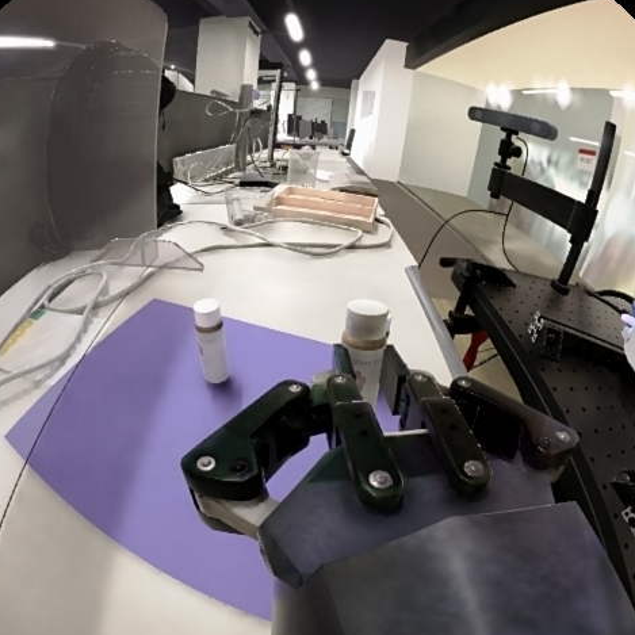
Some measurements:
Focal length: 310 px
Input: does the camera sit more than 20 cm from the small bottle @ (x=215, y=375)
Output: yes
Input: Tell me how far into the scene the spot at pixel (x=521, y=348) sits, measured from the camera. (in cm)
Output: 31.3 cm
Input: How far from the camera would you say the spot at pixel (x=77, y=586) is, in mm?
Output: 102 mm
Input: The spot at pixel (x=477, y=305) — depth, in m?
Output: 0.428 m
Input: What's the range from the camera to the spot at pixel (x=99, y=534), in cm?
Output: 13.9 cm
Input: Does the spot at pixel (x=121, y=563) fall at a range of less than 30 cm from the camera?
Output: yes
